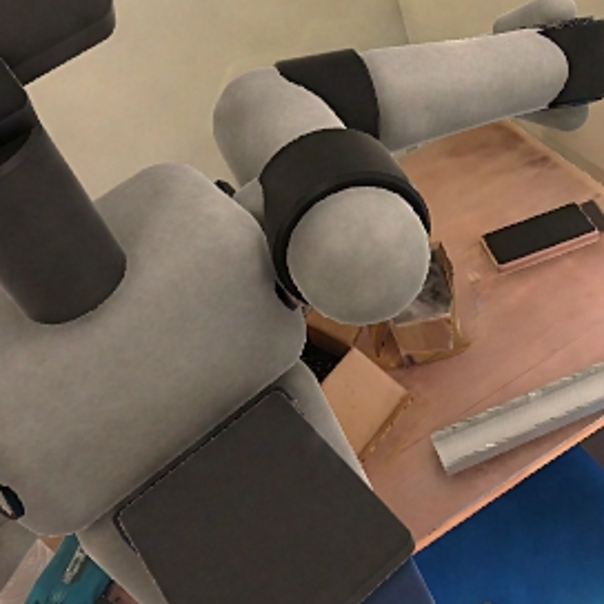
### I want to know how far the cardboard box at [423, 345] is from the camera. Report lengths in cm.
about 106.2cm

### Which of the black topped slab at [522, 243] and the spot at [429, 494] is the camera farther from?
the black topped slab at [522, 243]

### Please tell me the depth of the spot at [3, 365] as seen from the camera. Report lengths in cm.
about 43.6cm

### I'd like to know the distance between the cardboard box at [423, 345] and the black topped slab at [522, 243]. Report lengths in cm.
about 25.0cm

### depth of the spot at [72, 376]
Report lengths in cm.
about 44.2cm

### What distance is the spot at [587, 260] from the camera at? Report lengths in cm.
about 115.6cm

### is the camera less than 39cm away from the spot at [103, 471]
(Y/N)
N

